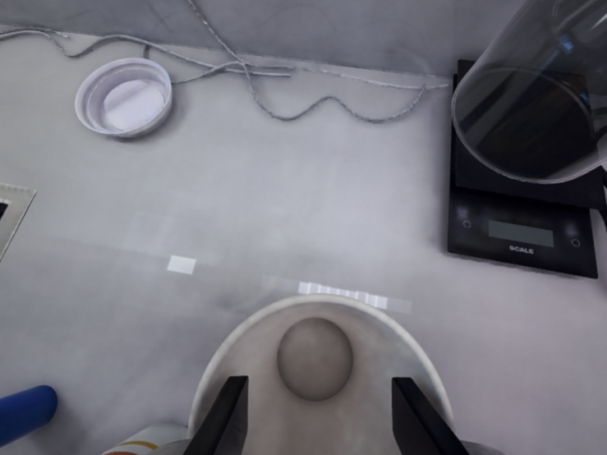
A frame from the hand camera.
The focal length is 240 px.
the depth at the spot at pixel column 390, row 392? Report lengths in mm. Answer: 120 millimeters
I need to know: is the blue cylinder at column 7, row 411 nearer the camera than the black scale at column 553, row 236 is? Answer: yes
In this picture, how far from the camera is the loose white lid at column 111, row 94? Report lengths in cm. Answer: 25.6 centimeters
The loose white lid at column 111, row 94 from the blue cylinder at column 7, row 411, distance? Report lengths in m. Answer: 0.275 meters
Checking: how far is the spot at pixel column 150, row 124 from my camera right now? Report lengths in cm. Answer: 23.8 centimeters
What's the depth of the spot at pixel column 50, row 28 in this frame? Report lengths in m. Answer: 0.294 meters
